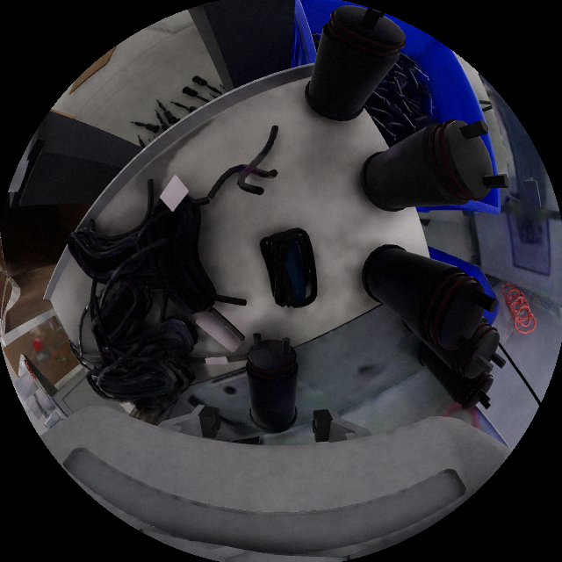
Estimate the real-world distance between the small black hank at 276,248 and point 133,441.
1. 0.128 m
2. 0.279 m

1.

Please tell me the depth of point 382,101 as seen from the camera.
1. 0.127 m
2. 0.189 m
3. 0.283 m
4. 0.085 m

3.

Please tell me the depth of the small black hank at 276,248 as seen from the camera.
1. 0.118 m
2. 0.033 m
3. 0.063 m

1.

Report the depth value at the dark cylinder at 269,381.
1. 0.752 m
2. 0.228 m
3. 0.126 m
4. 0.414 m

3.

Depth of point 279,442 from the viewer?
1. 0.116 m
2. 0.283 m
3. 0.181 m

3.

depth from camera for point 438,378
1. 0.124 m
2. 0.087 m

1.

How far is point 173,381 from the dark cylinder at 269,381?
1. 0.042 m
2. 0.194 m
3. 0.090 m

3.

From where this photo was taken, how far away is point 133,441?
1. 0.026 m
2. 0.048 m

2.

